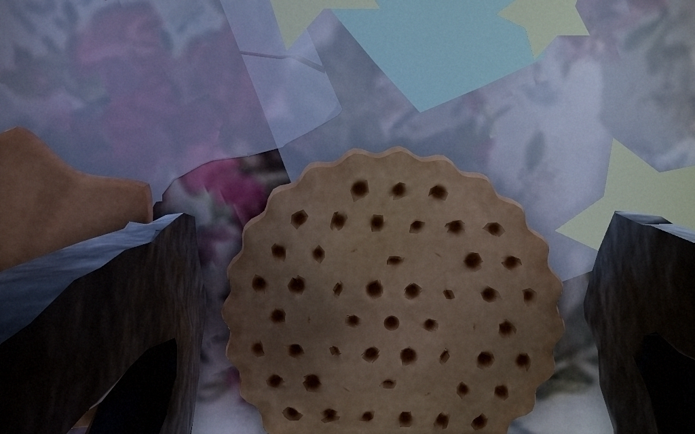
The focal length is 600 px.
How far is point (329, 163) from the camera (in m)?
0.081
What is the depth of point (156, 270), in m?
0.060
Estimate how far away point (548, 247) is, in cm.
8.0
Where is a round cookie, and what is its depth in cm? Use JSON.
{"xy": [463, 308], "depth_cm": 8.1}
